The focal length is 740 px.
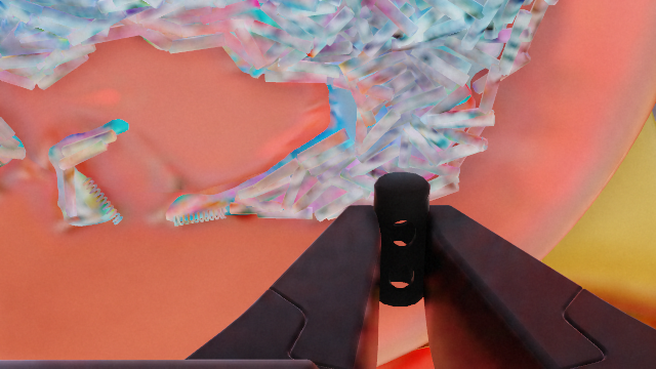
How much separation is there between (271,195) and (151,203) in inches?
1.13

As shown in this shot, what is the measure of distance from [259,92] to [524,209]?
0.060m

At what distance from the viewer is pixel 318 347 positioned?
0.065 meters

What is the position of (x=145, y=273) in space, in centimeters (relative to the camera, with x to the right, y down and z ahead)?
(-4.3, 2.1, 17.6)

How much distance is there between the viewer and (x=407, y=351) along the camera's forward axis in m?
0.164

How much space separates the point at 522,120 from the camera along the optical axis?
150 millimetres

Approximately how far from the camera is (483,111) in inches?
5.89

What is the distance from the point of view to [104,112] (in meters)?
0.162

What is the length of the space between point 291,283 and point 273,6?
0.076 m

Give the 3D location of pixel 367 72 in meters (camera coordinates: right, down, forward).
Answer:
(0.008, -0.023, 0.149)

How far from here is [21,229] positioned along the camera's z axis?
0.566 ft

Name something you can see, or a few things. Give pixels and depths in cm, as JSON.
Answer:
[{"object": "black plastic barrel", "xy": [407, 198], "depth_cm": 10.1}]

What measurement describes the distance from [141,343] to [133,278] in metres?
0.015

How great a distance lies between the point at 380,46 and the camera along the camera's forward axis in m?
0.145

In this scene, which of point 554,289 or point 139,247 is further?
point 139,247

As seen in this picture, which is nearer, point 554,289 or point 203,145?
point 554,289

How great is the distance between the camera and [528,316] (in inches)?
2.81

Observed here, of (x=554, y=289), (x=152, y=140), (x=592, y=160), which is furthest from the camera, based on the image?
(x=152, y=140)
